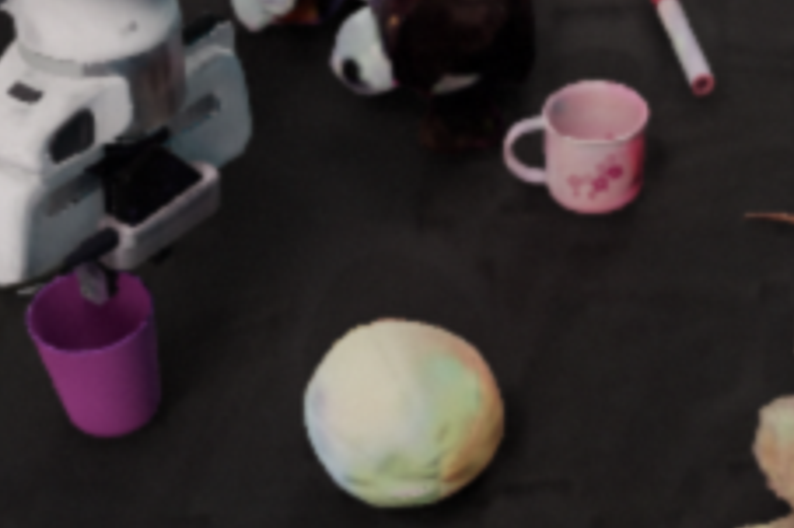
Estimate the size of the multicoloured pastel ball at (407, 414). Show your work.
True size ~ 11.2 cm
Endpoints: (304, 414), (503, 414)
Size in the image = 503 - 304 = 199 px
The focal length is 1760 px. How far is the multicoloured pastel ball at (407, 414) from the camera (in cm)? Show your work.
Depth = focal length * true size / size in the image = 1760 * 11.2 / 199 = 99.1 cm
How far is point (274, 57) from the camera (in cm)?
135.6
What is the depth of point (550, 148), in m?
1.174
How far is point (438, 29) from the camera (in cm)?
119.2
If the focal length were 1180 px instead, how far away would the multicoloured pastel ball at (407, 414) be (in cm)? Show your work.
Depth = focal length * true size / size in the image = 1180 * 11.2 / 199 = 66.4 cm
